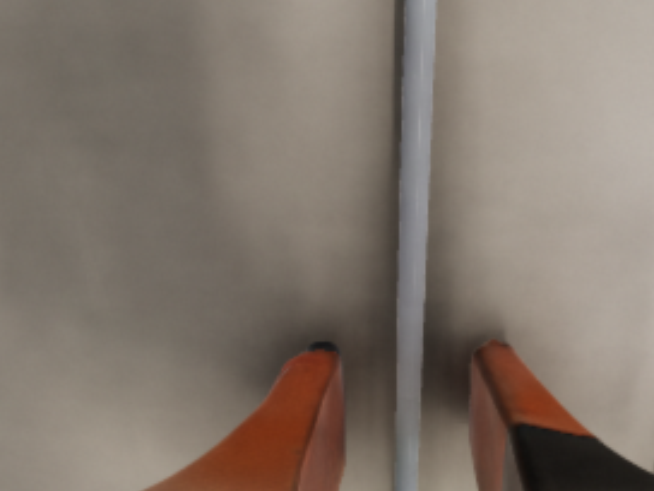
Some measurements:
Q1. What's the camera's distance to the spot at pixel (347, 184)?
A: 54 millimeters
B: 108 millimeters
C: 27 millimeters
A1. B

Q2. quick q: the spot at pixel (525, 311) under 140 millimeters from the cam?
A: Yes
B: No
A2. A

Q3. Is the spot at pixel (27, 383) at a shallower depth than the spot at pixel (446, 302)?
A: Yes
B: No
A3. B

